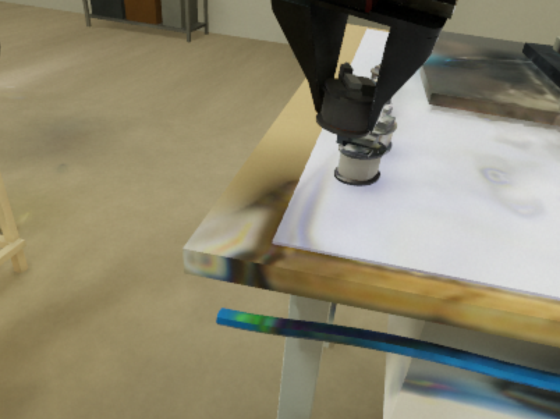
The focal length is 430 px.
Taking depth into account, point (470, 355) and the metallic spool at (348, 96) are 0.17 m apart.
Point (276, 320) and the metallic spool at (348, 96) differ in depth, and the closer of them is the metallic spool at (348, 96).
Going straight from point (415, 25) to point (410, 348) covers 0.19 m.
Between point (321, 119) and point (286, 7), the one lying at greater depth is point (321, 119).
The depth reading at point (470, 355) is 0.26 m.
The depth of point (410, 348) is 0.26 m.
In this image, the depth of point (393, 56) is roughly 0.19 m.
